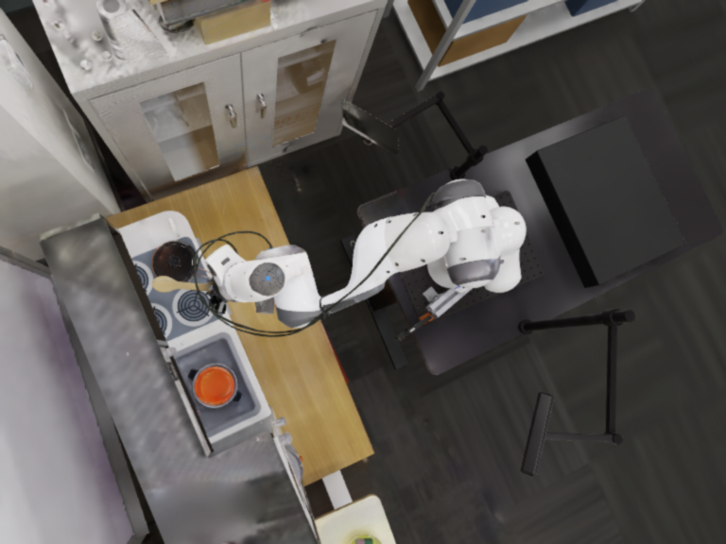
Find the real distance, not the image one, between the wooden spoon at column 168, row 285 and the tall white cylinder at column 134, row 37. 0.61 meters.
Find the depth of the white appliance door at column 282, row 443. 1.35 meters.
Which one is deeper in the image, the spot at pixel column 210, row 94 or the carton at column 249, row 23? The spot at pixel column 210, row 94.
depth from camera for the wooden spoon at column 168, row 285 1.45 meters.
